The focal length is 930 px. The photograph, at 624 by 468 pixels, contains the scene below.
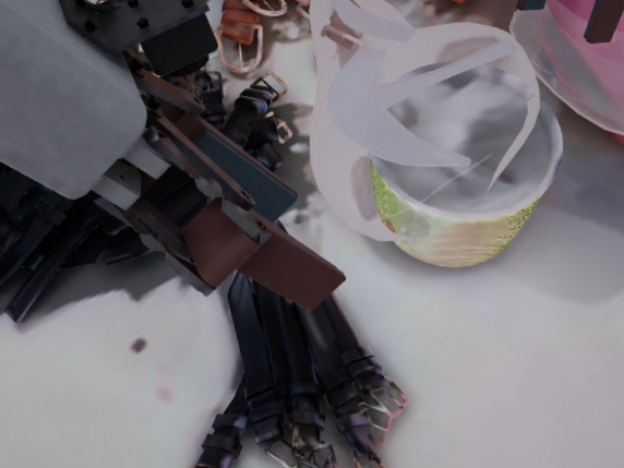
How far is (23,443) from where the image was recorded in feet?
1.98

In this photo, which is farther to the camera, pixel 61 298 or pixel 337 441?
pixel 61 298

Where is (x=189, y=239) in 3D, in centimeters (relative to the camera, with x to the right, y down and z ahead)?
(-4.4, 0.2, 33.2)

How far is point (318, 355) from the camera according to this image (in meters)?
0.62

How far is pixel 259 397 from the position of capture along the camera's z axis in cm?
60.6

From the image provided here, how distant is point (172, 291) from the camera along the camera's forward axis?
659 mm

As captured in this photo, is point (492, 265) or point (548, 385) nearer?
point (548, 385)

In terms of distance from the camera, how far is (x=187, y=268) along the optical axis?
318mm

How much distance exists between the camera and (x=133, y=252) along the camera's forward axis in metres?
0.65

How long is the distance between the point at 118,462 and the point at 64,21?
372mm

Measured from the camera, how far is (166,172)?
66.5 centimetres

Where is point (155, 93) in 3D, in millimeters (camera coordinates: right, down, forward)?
(-59, -53, 351)

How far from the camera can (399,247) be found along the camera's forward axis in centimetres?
67.4

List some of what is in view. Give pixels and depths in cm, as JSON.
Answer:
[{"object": "round container", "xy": [372, 81], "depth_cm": 63.7}]

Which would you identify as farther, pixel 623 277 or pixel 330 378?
pixel 623 277

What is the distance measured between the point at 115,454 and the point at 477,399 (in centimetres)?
24.0

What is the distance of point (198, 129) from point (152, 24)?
0.08m

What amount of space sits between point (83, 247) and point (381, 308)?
217 mm
